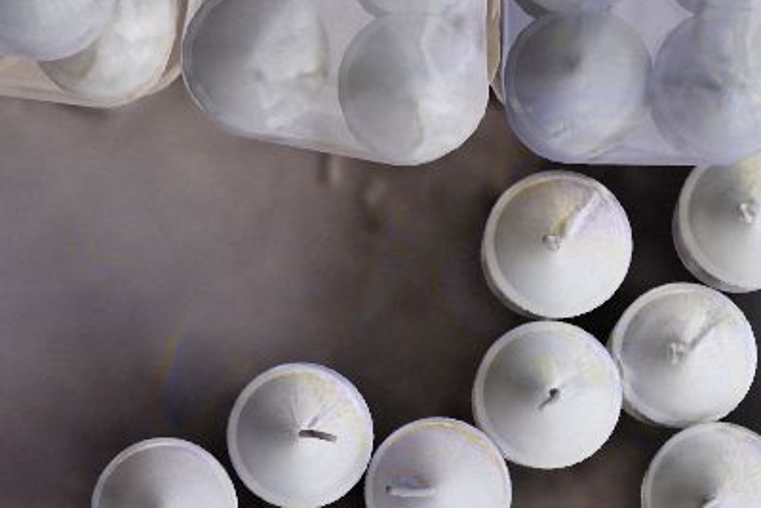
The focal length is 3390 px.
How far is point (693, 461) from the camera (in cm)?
87.8
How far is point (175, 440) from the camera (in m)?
0.88
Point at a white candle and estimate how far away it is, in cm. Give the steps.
Pixel: (299, 451)
Edges: (226, 435), (372, 435)
Apparent span = 372 − 226 = 146 px
Physical span ≈ 3.8 cm
Distance = focal length × physical span / apparent span = 3390 × 3.8 / 146 = 88.2 cm
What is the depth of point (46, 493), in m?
0.92
